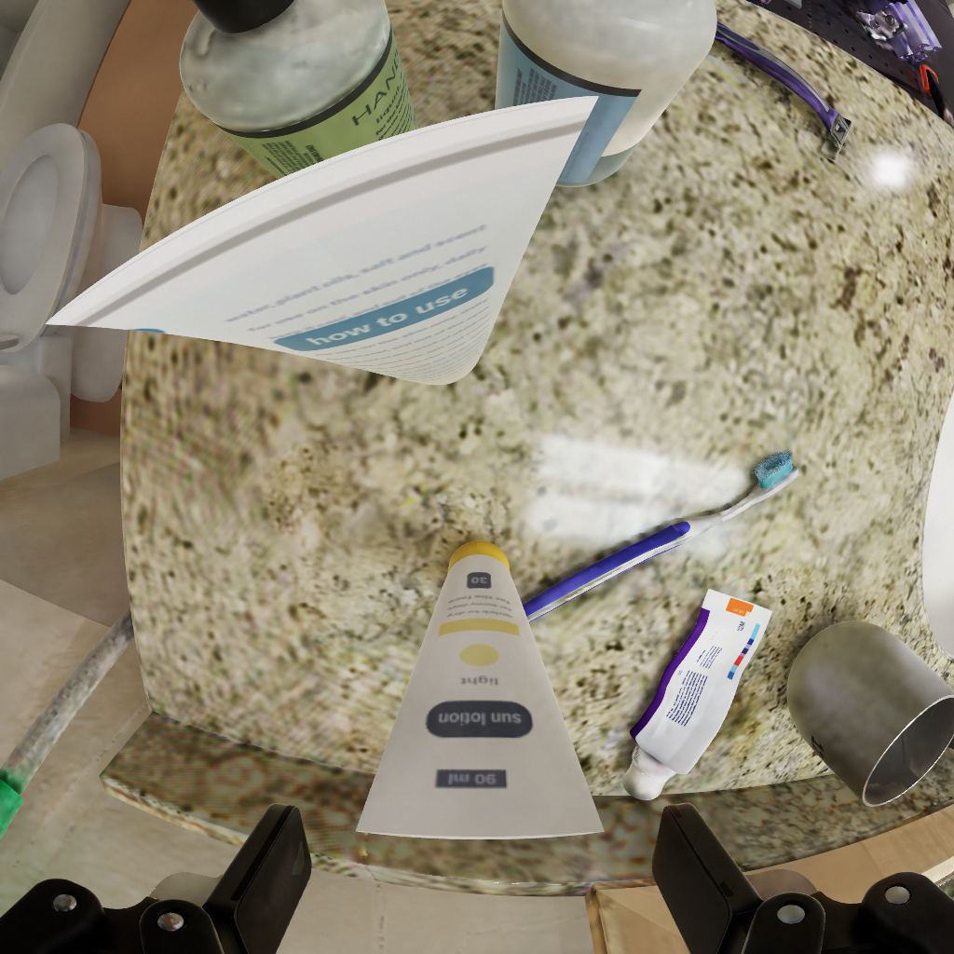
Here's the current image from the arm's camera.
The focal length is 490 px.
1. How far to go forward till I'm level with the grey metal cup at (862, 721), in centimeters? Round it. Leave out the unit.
8
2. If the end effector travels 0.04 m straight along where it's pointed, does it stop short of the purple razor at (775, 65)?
yes
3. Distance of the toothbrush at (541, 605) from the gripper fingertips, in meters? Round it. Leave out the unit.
0.15
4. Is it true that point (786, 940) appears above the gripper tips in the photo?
no
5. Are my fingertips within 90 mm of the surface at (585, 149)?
no
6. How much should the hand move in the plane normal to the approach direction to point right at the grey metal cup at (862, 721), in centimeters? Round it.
right by 20 and down by 4
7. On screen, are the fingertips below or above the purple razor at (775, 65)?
below
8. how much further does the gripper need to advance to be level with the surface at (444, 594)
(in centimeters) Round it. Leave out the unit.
10
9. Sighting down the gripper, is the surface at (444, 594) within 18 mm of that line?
no
